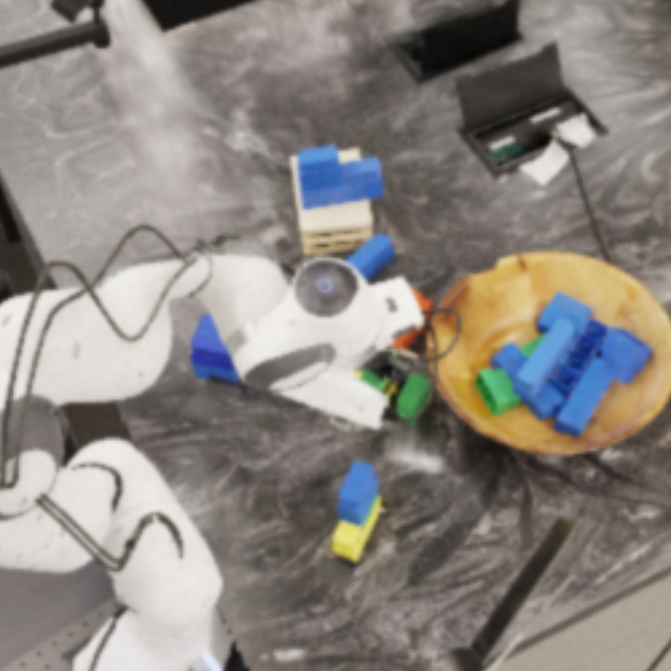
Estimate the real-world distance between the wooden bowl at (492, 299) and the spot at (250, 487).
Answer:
0.46 metres
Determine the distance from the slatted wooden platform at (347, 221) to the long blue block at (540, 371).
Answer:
0.41 metres
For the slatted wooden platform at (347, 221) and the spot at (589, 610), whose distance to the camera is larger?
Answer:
the slatted wooden platform at (347, 221)
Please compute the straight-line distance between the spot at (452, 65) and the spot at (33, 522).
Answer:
1.30 metres
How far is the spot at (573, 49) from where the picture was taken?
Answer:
2.19 metres
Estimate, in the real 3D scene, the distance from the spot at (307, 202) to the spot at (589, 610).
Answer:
0.76 metres
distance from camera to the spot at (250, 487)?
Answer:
1.67 metres
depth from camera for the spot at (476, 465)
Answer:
1.67 metres
